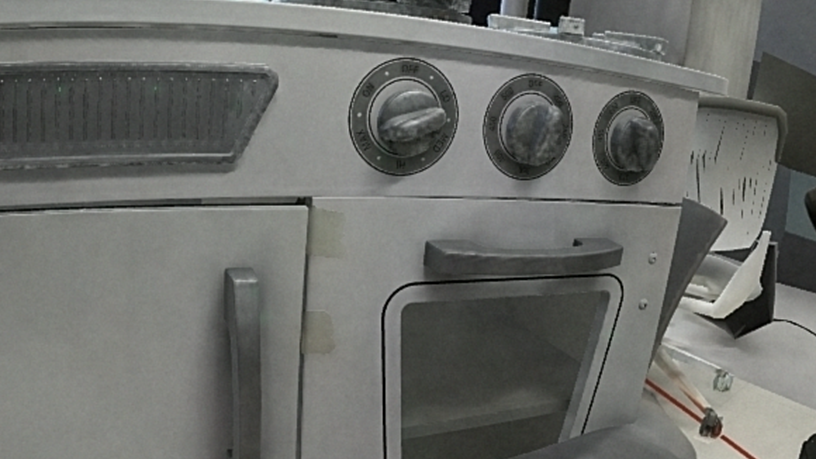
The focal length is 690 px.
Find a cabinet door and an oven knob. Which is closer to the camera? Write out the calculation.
Cabinet door: at (90, 354), depth ≈ 29.1 cm
Oven knob: at (524, 140), depth ≈ 35.4 cm
Comparison: 29.1 < 35.4
Answer: cabinet door
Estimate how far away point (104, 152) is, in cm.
26.6
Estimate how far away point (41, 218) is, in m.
0.261
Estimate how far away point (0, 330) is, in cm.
26.7
